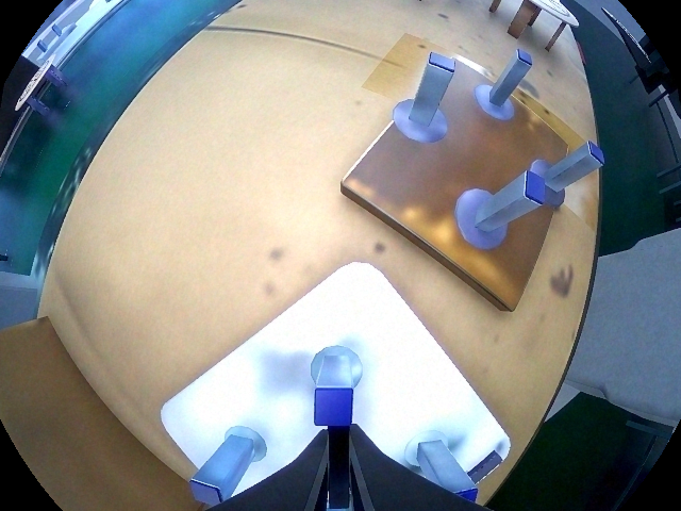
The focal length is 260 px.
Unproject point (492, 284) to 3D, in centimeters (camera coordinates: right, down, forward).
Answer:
(7.6, 1.5, 11.4)

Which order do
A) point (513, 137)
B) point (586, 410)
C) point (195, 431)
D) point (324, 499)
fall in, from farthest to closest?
point (586, 410) → point (513, 137) → point (195, 431) → point (324, 499)

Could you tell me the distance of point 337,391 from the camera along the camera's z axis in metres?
0.063

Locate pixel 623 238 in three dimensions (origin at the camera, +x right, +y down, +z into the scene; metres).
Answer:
(1.762, -0.103, 0.926)

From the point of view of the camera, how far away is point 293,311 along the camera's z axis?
109 millimetres

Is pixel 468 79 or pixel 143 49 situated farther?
pixel 143 49

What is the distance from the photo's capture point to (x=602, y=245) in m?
0.920

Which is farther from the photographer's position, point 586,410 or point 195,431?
point 586,410

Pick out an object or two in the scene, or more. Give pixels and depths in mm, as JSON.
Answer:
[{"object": "brown jig plate", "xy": [433, 157], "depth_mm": 126}]

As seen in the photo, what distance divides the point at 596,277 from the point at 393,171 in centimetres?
31.5

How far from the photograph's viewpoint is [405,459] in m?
0.096

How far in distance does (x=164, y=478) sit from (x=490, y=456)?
196 mm

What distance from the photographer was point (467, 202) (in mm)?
120

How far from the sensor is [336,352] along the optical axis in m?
0.104

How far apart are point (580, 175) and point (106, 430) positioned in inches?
13.17

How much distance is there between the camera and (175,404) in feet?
0.329

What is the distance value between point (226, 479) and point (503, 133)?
0.225m

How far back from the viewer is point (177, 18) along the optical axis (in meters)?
0.183
